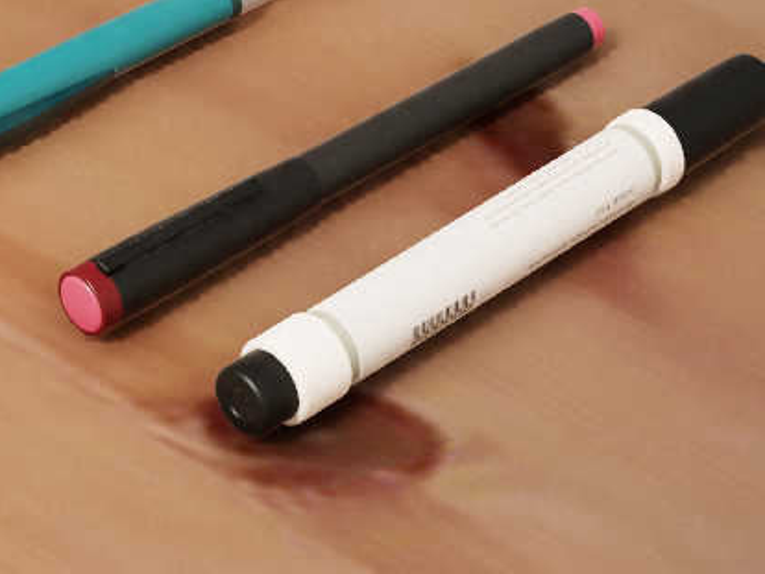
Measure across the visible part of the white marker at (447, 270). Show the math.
True size ~ 1.5 cm
Edges: (428, 238), (471, 309)
Size in the image = sqrt((471 - 428)**2 + (309 - 238)**2) = 83 px
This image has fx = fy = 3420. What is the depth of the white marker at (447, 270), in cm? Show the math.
Distance = focal length * true size / size in the image = 3420 * 1.5 / 83 = 61.8 cm
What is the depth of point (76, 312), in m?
0.622
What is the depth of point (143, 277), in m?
0.621
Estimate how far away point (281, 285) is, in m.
0.638
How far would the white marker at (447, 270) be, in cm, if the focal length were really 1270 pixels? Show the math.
Distance = focal length * true size / size in the image = 1270 * 1.5 / 83 = 23.0 cm
